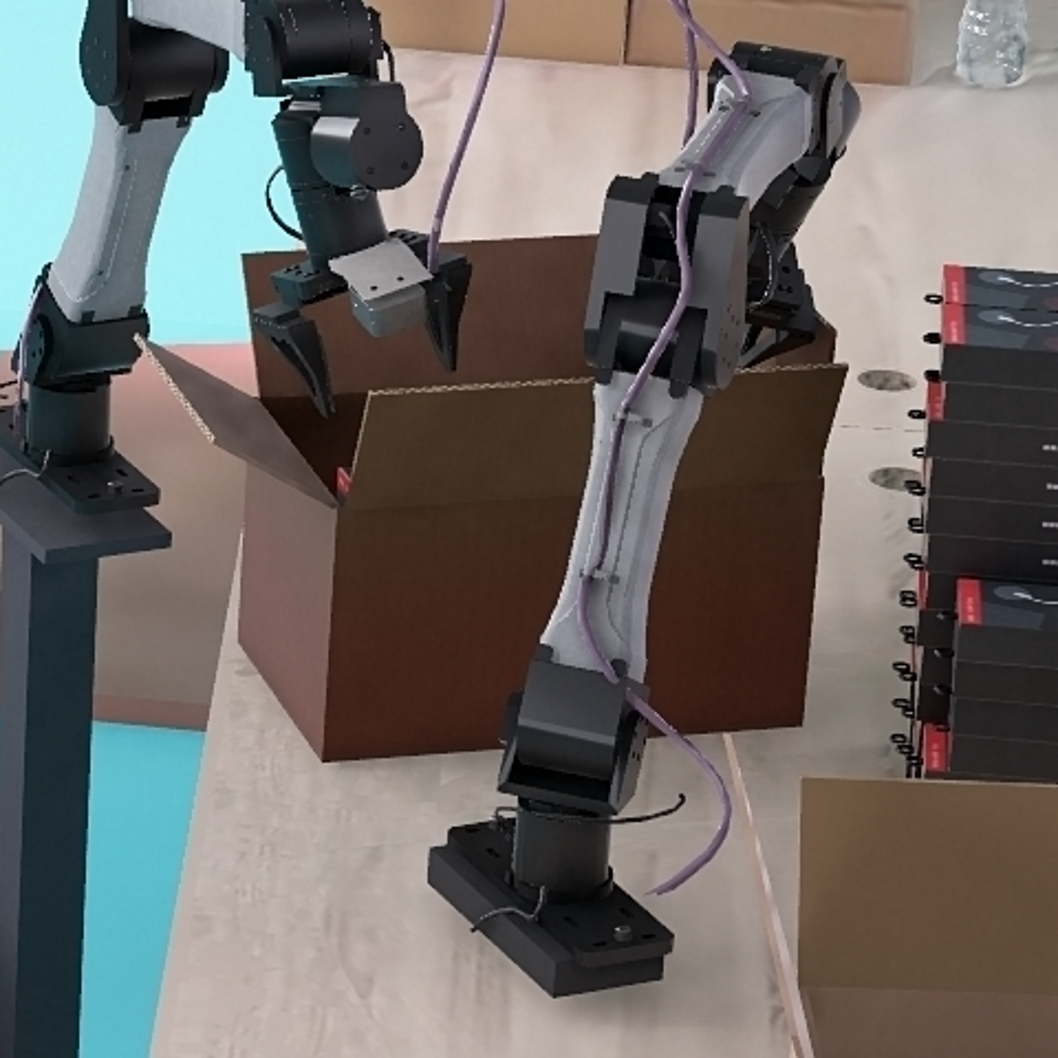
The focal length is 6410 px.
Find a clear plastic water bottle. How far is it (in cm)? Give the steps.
Location: (986, 40)
Endpoints: (959, 42), (1026, 42)
Apparent size = 1026 - 959 = 67 px
Physical size: about 6.1 cm
Distance = focal length * physical size / apparent size = 6410 * 6.1 / 67 = 583.6 cm
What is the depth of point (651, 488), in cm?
413.4
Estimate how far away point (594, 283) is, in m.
4.151
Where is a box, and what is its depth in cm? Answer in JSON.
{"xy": [984, 278], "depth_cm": 436.9}
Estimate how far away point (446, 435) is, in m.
4.345
